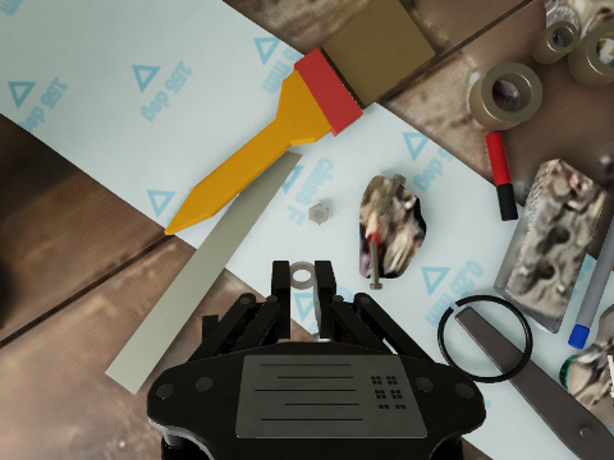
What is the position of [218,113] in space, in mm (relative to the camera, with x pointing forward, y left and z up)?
(214, 58, 75)

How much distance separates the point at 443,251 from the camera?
0.223m

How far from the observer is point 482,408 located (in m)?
0.090

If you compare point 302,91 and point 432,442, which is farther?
point 302,91

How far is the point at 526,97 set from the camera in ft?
0.718

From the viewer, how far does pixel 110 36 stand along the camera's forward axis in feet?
0.689

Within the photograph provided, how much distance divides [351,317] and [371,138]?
135mm

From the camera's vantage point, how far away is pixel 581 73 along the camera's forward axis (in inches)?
8.88

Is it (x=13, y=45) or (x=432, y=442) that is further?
(x=13, y=45)

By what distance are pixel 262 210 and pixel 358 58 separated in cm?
11.1

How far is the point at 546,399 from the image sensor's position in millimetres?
221

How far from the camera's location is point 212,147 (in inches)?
8.41

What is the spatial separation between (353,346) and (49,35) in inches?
10.37

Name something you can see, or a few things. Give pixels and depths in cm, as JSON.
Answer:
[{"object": "small washer", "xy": [301, 286], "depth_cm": 15.5}, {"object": "tapered flat blade", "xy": [569, 421], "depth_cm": 22.2}]

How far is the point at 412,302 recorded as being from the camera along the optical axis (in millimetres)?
221

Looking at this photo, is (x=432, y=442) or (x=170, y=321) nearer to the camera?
(x=432, y=442)

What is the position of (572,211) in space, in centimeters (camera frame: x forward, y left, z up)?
(21.3, -15.6, 1.1)

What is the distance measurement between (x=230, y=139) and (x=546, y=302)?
21.5 cm
